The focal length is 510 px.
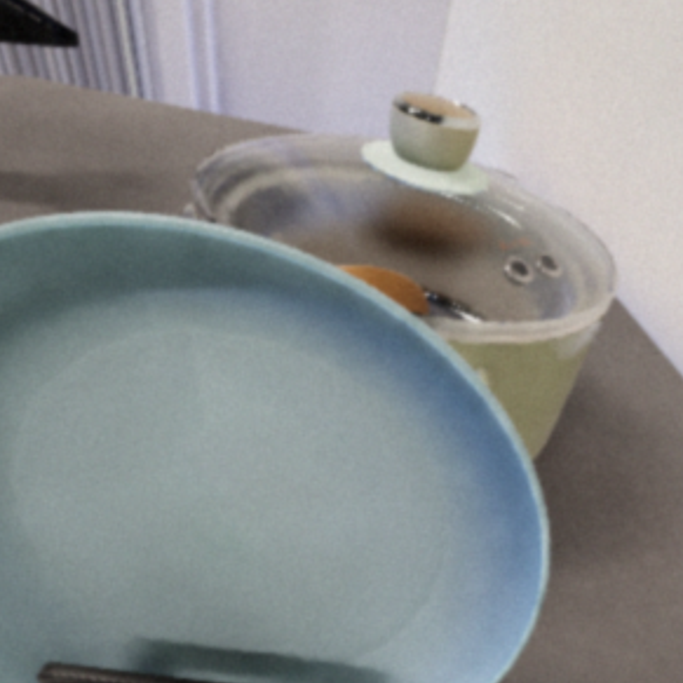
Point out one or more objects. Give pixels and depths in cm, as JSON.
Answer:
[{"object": "blue plate", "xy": [388, 487], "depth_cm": 15.2}]

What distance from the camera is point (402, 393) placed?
14.2cm

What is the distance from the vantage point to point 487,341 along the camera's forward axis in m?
0.226

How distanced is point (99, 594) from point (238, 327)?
0.117 meters

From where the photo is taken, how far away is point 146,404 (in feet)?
0.508

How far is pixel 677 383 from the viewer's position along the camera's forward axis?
0.479 metres

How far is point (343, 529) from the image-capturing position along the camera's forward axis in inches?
6.22

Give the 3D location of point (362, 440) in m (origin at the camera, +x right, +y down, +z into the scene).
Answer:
(0.008, 0.032, 0.149)

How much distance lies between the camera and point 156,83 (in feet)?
5.222

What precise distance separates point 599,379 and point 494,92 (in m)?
0.831

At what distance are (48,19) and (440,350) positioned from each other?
2.018 feet

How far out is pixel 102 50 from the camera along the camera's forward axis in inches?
60.92

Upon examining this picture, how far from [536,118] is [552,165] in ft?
0.390

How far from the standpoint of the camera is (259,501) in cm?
15.9

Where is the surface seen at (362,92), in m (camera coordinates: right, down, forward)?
(0.088, -0.578, 1.614)
